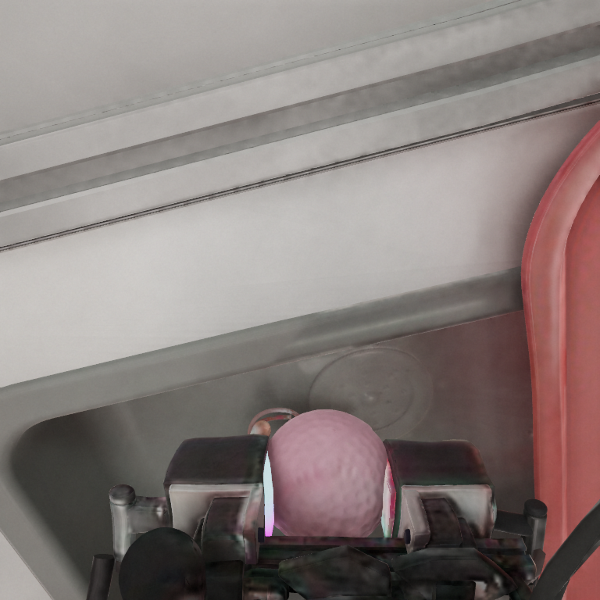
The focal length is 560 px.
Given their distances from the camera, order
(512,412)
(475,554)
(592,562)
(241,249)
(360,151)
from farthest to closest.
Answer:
(512,412), (592,562), (241,249), (360,151), (475,554)

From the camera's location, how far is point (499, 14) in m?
0.14

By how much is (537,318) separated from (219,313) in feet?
0.32

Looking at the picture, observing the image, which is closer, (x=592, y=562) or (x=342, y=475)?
(x=342, y=475)

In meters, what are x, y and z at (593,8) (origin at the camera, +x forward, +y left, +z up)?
(0.136, -0.071, 0.071)

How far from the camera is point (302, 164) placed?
0.15 m

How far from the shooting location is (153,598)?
0.10m

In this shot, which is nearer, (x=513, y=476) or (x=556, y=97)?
(x=556, y=97)

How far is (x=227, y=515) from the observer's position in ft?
0.46

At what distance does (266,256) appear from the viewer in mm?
172

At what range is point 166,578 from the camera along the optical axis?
0.340 ft

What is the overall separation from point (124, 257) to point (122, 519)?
0.07 m

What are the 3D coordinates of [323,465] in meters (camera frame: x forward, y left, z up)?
(0.157, -0.007, -0.046)

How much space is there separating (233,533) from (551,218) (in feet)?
0.37

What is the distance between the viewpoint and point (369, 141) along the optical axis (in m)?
0.15

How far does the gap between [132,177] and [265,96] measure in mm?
42

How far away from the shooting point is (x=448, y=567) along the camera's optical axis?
0.423 ft
